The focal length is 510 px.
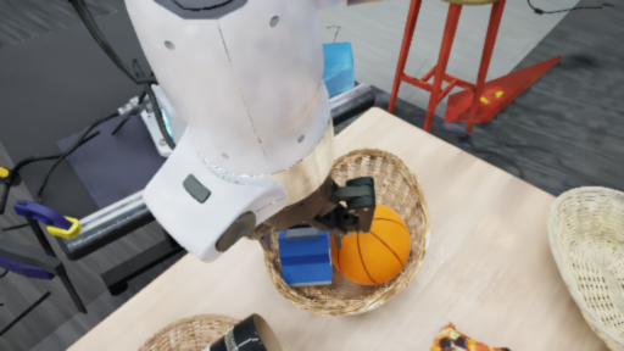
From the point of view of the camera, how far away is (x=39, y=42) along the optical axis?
43.76 inches

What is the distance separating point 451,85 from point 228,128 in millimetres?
2036

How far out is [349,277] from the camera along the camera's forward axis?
53.8cm

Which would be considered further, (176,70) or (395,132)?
(395,132)

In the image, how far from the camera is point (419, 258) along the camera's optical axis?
0.52 metres

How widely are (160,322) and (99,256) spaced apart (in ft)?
4.59

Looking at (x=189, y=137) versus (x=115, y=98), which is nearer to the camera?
(x=189, y=137)

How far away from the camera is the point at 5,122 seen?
36.25 inches

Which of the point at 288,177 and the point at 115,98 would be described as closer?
the point at 288,177

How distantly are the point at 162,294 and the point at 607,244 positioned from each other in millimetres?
532

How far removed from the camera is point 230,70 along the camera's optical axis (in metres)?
0.21

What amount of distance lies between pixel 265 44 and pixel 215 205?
0.12 metres

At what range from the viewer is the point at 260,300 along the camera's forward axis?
55.6 centimetres

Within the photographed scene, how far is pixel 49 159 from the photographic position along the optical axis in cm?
82.1

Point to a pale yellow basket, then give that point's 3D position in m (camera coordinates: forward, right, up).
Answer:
(603, 263), at (0.598, 0.342, -0.104)

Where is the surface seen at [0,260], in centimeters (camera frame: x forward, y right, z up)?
(80.4, -49.1, -13.3)

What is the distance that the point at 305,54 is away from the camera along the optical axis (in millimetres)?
234

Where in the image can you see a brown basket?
[160, 345]

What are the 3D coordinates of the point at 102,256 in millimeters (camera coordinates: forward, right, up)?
(1797, -736, -286)

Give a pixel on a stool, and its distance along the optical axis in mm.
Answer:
[477, 89], 2145 mm
